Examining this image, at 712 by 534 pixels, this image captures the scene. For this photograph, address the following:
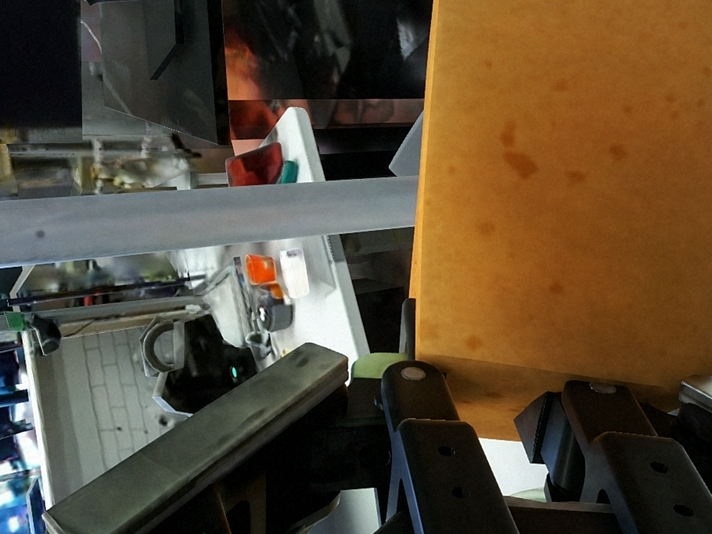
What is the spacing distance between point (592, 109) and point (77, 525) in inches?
4.35

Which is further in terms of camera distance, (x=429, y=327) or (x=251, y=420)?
(x=429, y=327)

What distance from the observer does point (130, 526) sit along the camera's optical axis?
0.256ft

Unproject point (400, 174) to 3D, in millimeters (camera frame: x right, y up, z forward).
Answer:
(39, 79, 593)

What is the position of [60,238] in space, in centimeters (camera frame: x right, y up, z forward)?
(-11.2, 1.1, 25.1)

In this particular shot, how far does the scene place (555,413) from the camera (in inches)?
5.22

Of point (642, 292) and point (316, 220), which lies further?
point (316, 220)

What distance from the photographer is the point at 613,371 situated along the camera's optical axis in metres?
0.124

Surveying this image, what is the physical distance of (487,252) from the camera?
127 millimetres

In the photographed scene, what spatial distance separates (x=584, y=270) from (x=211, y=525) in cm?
8.1

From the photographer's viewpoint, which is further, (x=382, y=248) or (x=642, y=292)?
(x=382, y=248)

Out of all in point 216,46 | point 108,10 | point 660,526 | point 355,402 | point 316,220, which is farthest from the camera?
point 108,10

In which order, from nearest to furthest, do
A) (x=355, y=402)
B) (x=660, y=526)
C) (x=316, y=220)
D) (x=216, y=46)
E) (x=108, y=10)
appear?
(x=660, y=526), (x=355, y=402), (x=316, y=220), (x=216, y=46), (x=108, y=10)

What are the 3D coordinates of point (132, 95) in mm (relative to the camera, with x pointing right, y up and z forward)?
(-490, 374, 1482)

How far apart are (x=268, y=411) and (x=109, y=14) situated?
1672mm

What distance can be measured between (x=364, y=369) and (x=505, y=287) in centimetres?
3.2

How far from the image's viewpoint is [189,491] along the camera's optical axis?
0.285ft

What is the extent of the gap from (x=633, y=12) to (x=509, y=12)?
2.3 cm

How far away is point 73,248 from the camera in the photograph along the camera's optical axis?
25.6 centimetres

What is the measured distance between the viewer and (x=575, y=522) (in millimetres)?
93

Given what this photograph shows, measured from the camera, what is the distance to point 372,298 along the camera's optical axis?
187.9cm

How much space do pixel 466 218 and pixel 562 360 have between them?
1.24 inches

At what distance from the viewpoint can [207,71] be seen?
1102 mm
